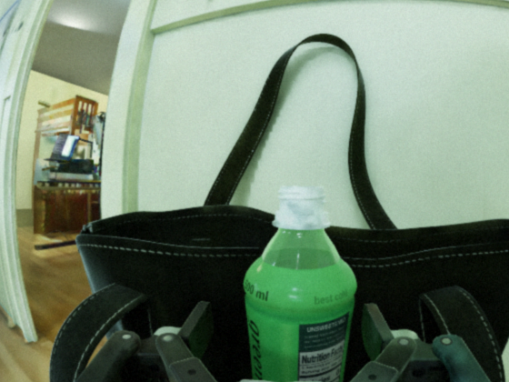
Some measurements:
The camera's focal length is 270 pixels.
> to point at the spot at (116, 229) how must the gripper move in left right and up down
left: 0.18 m / up: 0.02 m
> How far ahead of the fingertips is the spot at (117, 197), measured along the gripper's pointing direction?
about 0.29 m
> What move in the plane normal to the approach direction makes the tool tip face the spot at (117, 197) head-on?
left: 0.34 m / up: 0.02 m
> Gripper needs to go left or right to reach the spot at (172, 92)?
left
> how much further forward from the fingertips to the spot at (172, 92)
about 0.32 m
> Robot self-check: advance 0.037 m in gripper direction; still short of the spot at (116, 229)?
yes
